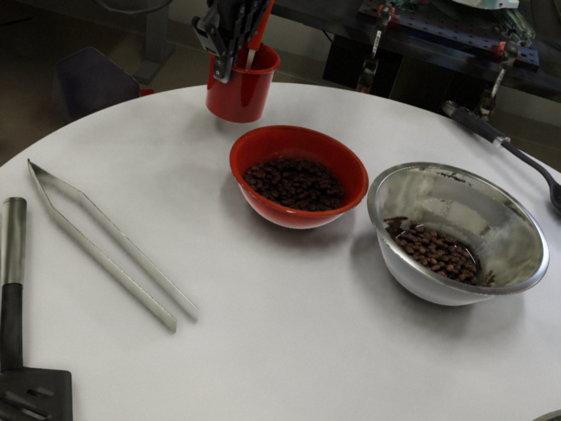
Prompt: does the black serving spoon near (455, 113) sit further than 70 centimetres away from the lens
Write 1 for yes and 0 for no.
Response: 1

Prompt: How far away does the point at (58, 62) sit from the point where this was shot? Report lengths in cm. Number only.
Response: 175

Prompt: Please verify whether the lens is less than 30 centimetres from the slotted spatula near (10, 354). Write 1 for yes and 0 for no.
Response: 0

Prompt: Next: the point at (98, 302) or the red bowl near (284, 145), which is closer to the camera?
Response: point at (98, 302)

